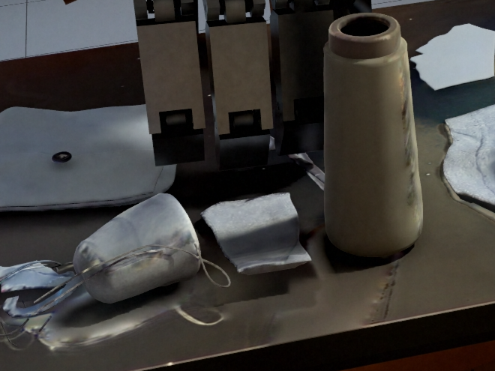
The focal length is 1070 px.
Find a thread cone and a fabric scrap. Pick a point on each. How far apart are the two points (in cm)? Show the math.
Thread cone: pixel (374, 163), depth ≈ 53.6 cm
Fabric scrap: pixel (266, 230), depth ≈ 59.0 cm
Gap in the image plane ≈ 6.9 cm
Depth gap = 59.0 - 53.6 = 5.4 cm
Distance = √(gap in the image plane² + depth gap²) = √(6.9² + 5.4²) = 8.8 cm
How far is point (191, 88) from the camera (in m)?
0.586
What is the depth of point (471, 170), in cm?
63.1
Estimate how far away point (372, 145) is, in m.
0.531
